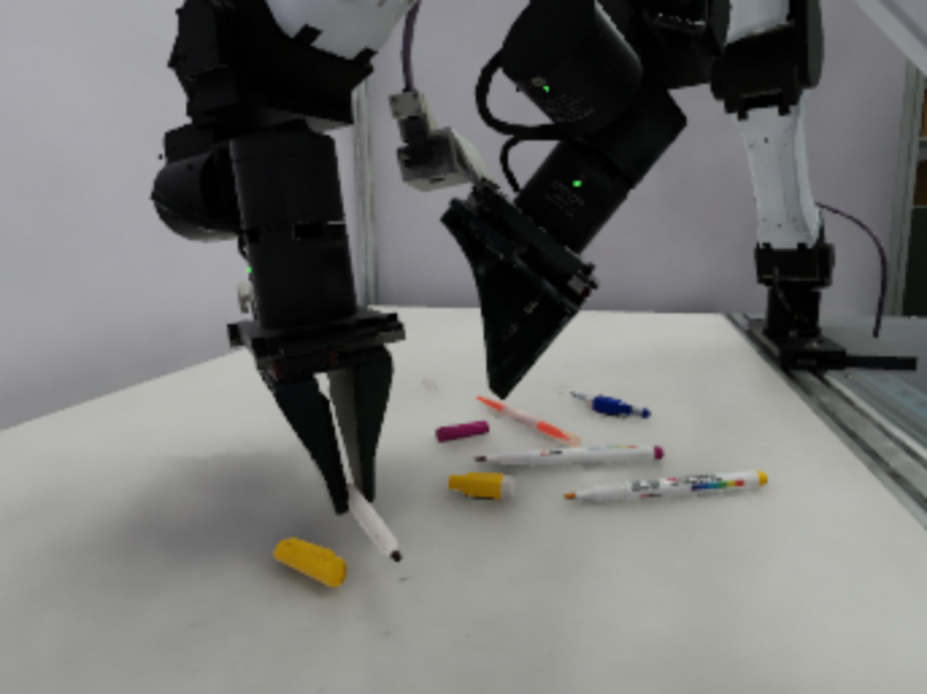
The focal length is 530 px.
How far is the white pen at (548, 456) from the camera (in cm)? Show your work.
Real size ~ 13.6 cm
Edge pixels: (476, 459), (664, 452)
Apparent size = sqrt((664 - 476)**2 + (459 - 452)**2) = 188 px
Distance = focal length * real size / apparent size = 530 * 13.6 / 188 = 38.3 cm
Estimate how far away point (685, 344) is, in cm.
74.8
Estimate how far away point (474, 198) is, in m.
0.315
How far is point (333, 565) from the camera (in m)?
0.259
